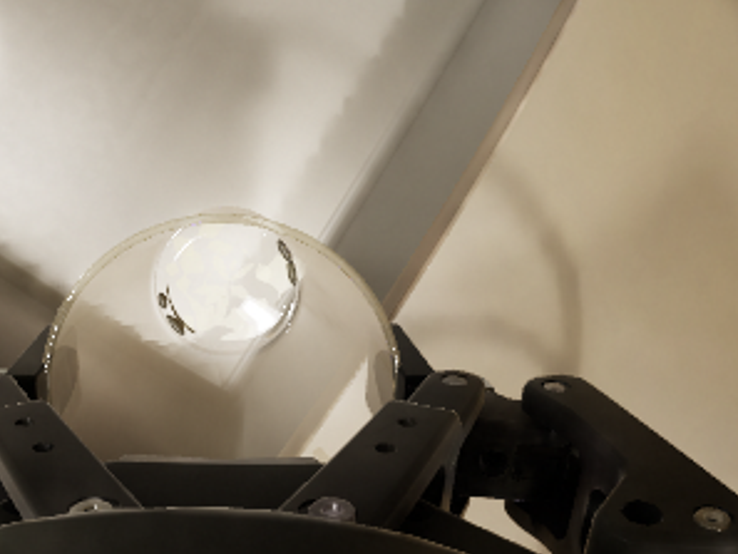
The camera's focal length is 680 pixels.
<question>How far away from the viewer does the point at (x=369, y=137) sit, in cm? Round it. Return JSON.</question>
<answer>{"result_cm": 45}</answer>
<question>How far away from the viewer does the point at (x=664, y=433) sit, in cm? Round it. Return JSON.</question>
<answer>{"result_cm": 32}</answer>
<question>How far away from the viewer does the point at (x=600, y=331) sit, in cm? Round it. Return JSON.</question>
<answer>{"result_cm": 30}</answer>
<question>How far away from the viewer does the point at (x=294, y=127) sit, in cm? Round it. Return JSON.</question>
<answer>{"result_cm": 44}</answer>
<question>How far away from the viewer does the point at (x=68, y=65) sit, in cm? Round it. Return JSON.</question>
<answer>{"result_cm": 40}</answer>
